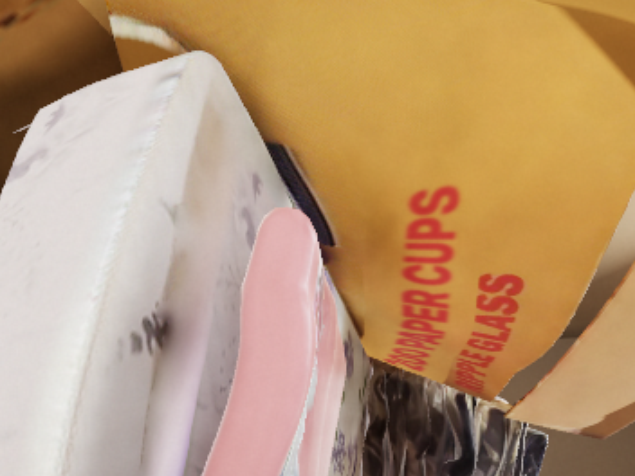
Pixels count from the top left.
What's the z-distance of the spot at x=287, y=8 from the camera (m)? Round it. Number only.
0.15
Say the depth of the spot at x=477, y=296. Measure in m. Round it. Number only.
0.28
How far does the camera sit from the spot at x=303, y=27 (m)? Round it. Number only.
0.15
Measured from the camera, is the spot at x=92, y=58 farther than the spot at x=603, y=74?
Yep
